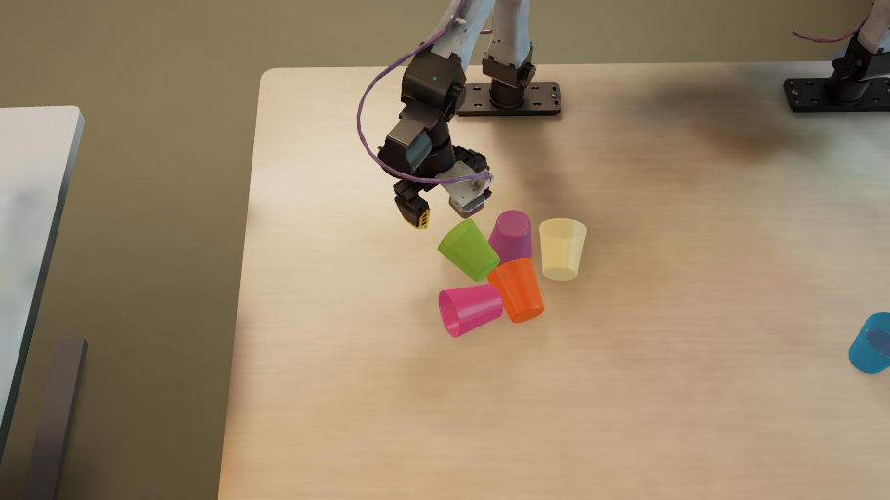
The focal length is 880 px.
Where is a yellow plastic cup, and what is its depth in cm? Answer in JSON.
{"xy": [556, 233], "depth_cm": 143.4}
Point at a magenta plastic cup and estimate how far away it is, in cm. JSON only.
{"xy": [468, 306], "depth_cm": 136.7}
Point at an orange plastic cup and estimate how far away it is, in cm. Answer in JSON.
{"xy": [523, 295], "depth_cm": 138.4}
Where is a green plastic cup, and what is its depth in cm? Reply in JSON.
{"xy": [466, 254], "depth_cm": 142.8}
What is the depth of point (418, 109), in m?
1.26
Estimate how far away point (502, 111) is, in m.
1.63
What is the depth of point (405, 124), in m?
1.24
